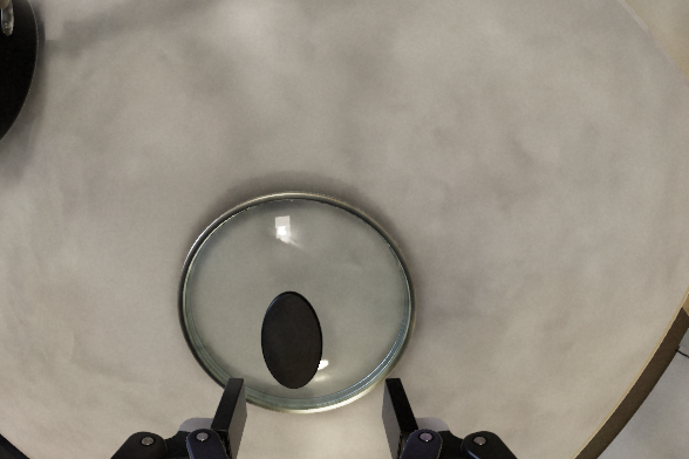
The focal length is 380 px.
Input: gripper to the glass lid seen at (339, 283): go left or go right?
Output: Right
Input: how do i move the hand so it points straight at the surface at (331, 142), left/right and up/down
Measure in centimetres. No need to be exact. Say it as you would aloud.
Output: Right by one centimetre / up by twelve centimetres
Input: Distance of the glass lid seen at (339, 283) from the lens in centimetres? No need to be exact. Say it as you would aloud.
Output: Twenty-four centimetres
